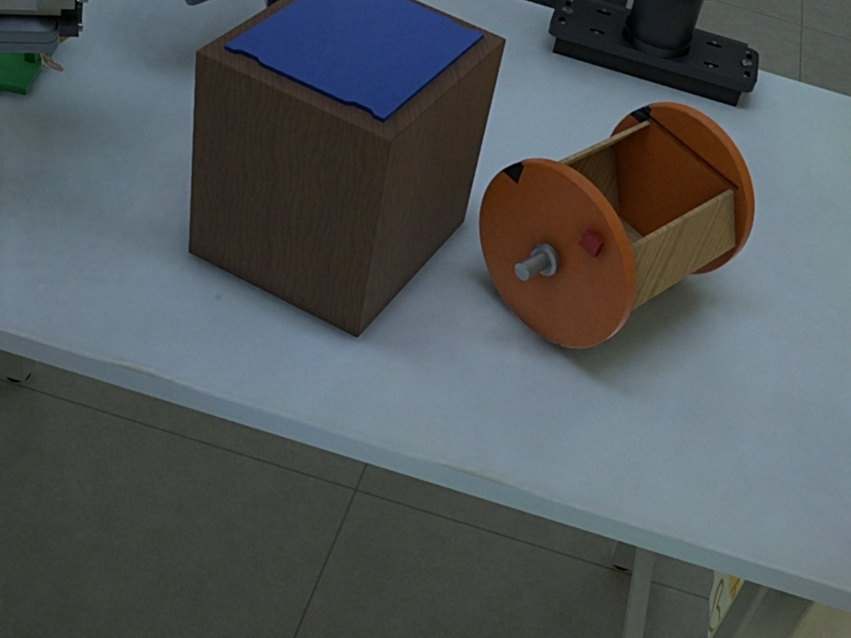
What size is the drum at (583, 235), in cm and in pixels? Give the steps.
Real size ≈ 19.1 cm
Endpoints: (497, 290), (733, 141)
Size in pixels = sqrt((733 - 497)^2 + (290 - 141)^2) = 279 px
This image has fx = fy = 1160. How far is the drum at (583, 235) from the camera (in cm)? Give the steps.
Distance from the camera = focal length * real size / size in pixels = 1160 * 19.1 / 279 = 79.4 cm
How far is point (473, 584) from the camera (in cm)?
149.4
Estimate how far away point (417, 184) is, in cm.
72.7
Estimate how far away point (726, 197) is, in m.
0.796
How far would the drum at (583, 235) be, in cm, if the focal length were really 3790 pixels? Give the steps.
Distance from the camera = focal length * real size / size in pixels = 3790 * 19.1 / 279 = 259.5 cm
